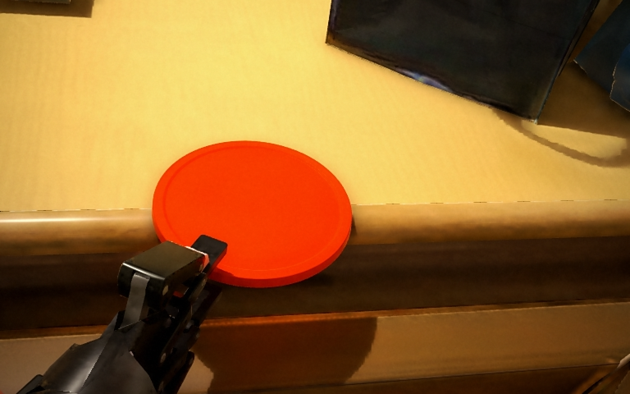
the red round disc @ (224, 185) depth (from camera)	53.8cm
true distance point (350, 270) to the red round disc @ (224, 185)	14.3cm
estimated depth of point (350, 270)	59.6cm
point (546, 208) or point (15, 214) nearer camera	point (15, 214)
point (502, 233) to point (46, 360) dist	38.4cm
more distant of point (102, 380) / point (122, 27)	point (122, 27)
